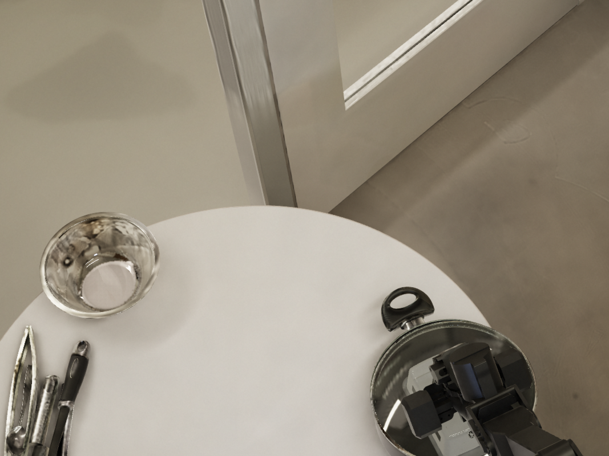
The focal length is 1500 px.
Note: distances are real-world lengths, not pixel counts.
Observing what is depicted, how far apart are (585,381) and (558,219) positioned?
39.9 centimetres

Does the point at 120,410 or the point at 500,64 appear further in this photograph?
the point at 500,64

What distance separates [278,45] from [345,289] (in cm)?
55.7

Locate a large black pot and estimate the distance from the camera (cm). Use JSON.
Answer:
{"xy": [395, 320], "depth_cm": 232.8}

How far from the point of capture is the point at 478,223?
3.36 meters

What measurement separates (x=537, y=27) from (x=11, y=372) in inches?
65.53

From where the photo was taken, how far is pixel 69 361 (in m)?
2.44

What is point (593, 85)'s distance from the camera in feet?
11.53

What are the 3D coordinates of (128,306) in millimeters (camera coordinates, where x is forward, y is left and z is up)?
(2416, 283, -126)

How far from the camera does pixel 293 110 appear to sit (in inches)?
117.80

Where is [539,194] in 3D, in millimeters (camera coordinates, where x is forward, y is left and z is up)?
(3379, -531, 77)

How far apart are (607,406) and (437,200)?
24.21 inches

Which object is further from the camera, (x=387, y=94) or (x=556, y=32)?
(x=556, y=32)

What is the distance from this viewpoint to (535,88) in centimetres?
352.7

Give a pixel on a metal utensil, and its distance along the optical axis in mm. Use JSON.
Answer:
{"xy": [15, 439], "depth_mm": 2387}

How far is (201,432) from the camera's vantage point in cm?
237.7

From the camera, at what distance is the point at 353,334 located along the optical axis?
2440mm

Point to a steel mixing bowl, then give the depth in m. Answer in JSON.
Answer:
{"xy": [108, 254], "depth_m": 2.551}

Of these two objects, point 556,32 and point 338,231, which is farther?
point 556,32

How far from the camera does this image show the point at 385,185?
11.251 feet
